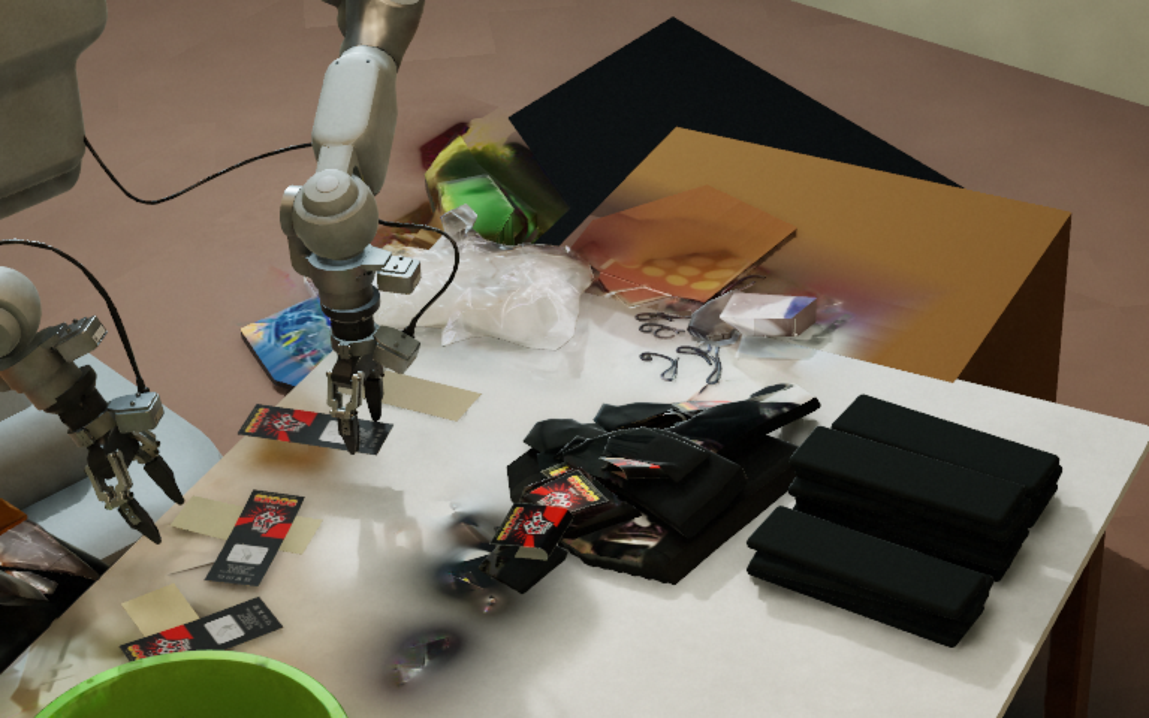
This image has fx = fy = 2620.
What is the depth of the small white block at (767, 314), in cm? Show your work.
Actual span ~ 12.8 cm
Edge pixels: (721, 312), (815, 318)
Span in pixels = sqrt((815 - 721)**2 + (318 - 312)**2) = 94 px
Depth = focal length * actual span / span in pixels = 2620 * 12.8 / 94 = 356.8 cm
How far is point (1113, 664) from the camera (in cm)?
358.6
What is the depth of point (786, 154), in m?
3.743
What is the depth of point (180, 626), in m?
2.892
